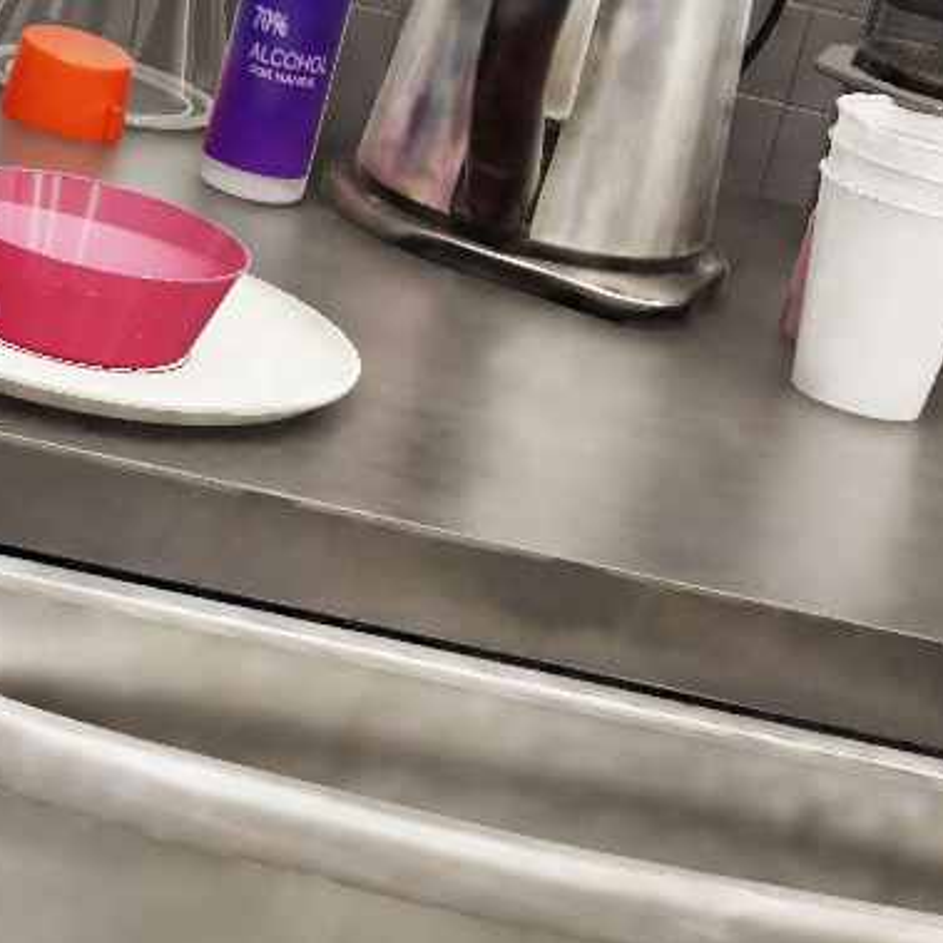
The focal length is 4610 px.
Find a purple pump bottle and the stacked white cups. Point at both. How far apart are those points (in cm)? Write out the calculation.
Purple pump bottle: pixel (257, 118), depth ≈ 194.8 cm
Stacked white cups: pixel (869, 292), depth ≈ 185.1 cm
Offset in the image plane ≈ 26.0 cm
Depth offset = 194.8 - 185.1 = 9.7 cm
Total distance = sqrt(offset in the image plane^2 + depth offset^2) = sqrt(26.0^2 + 9.7^2) = 27.8 cm
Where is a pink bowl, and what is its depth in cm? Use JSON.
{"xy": [28, 242], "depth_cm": 174.2}
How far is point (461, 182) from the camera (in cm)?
191.5
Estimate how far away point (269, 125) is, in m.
1.948
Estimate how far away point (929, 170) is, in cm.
183.1
